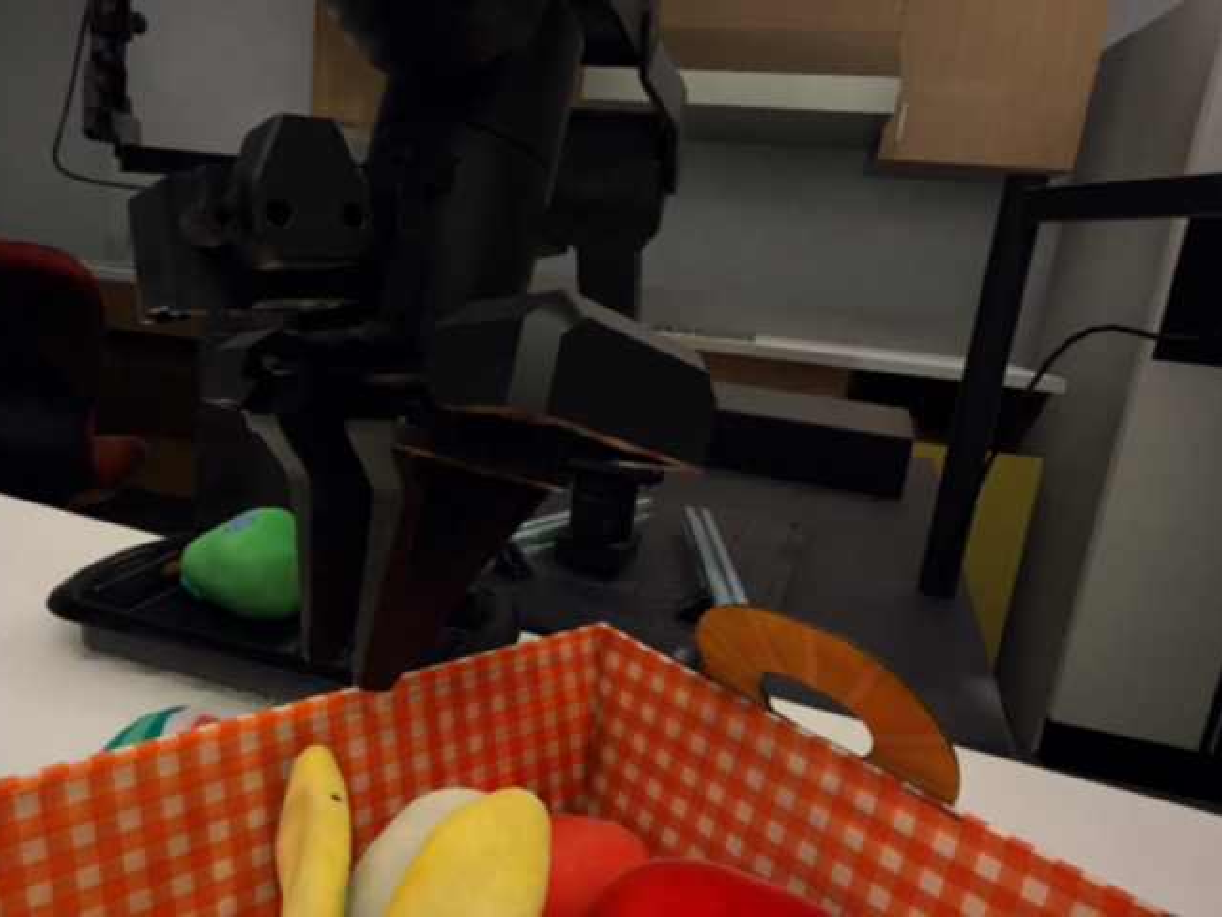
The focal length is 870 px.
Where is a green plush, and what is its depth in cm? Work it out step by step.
Pixel: (256, 547)
Opposite edges: (227, 521), (232, 611)
Apparent size = √((232 − 227)² + (611 − 521)²) = 90 px
Real size ≈ 5.3 cm
Depth = focal length × real size ÷ apparent size = 870 × 5.3 ÷ 90 = 51.2 cm
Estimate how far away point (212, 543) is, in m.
0.511
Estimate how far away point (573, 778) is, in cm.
30.3
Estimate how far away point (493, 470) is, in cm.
21.9
